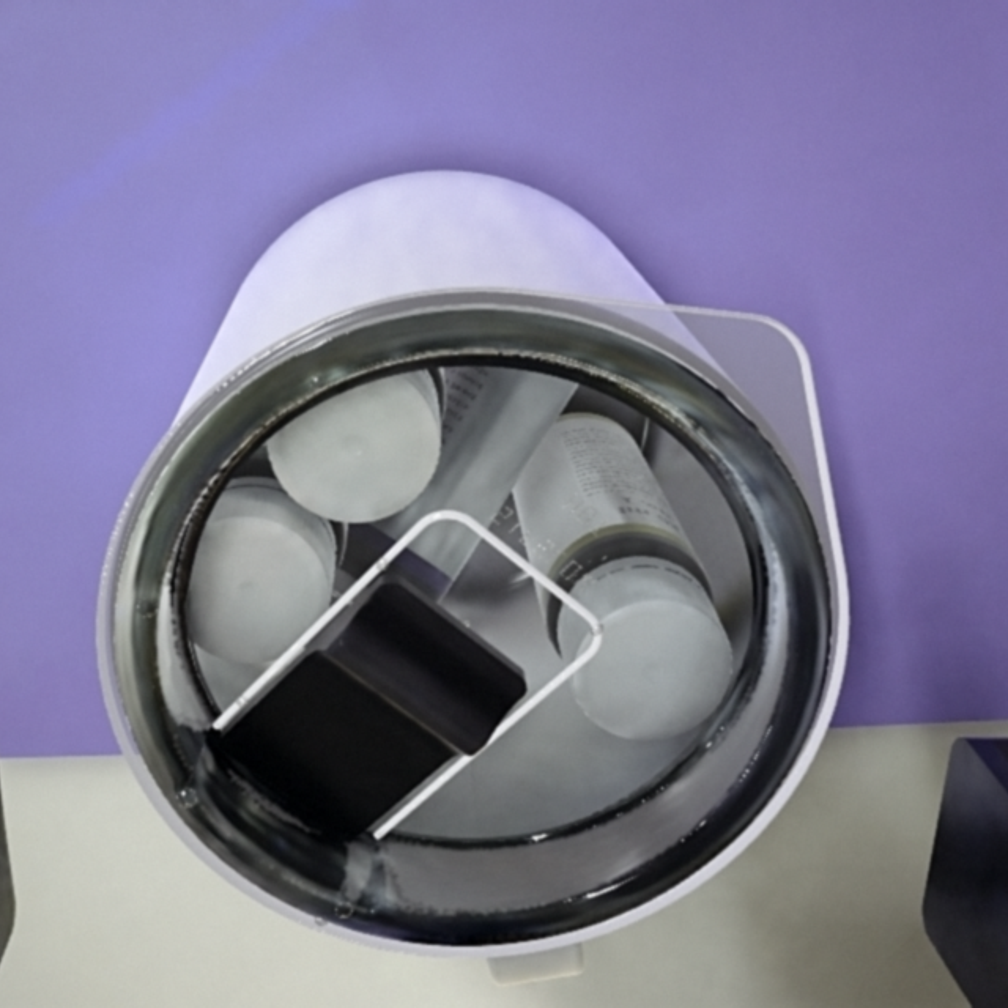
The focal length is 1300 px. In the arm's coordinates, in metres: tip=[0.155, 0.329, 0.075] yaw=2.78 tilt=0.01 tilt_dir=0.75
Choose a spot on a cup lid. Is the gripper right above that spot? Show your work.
Cup lid: at (489, 737)
Going straight down, the gripper lands at: (454, 635)
Offset right in the image ≈ 0.005 m
Offset up in the image ≈ -0.013 m
Image right, in the arm's axes = (cos(yaw), sin(yaw)) = (cos(2.78), sin(2.78)) = (-0.935, 0.354)
Image up, in the arm's axes = (-sin(yaw), cos(yaw)) = (-0.354, -0.935)
Move = offset right × image right + offset up × image up = 0.005 × (-0.935, 0.354) + (-0.013) × (-0.354, -0.935) = (0.000, 0.014) m
Target = tip + move = (0.155, 0.329) + (0.000, 0.014) = (0.155, 0.343) m
Distance to move = √(0.000² + 0.014²) = 0.014 m
Lined up (within 0.02 m)? 0.014 < 0.02, so yes
